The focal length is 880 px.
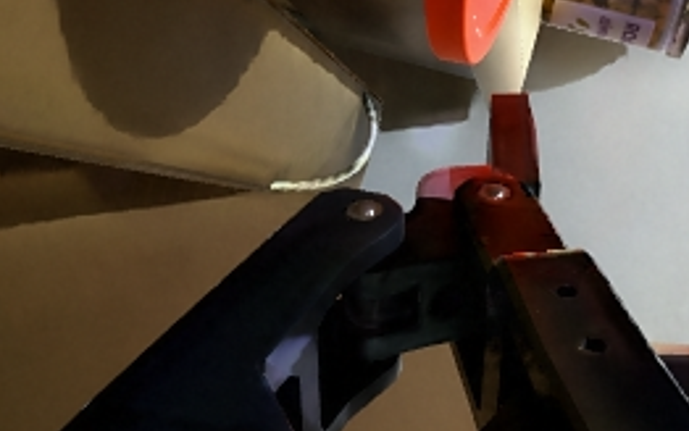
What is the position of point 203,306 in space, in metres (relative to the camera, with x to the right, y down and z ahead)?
(-0.015, 0.010, 0.104)

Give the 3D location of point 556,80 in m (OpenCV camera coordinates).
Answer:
(0.159, -0.101, 0.641)

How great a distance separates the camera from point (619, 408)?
8.0 cm

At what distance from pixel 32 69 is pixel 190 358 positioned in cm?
13.4

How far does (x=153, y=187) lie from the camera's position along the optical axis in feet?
1.35

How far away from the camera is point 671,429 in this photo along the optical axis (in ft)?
0.25

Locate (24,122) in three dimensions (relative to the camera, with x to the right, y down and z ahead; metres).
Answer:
(-0.072, -0.022, 0.217)

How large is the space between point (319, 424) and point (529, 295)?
3.5 cm

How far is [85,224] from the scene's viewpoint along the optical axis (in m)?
0.41

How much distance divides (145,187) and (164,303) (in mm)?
52

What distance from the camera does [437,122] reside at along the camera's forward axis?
66.0 centimetres

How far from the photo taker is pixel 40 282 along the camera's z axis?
40.9 centimetres

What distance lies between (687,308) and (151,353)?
1.928ft

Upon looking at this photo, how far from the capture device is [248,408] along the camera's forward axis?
0.09m

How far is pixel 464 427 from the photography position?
433 mm

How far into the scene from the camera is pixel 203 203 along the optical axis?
0.41 metres
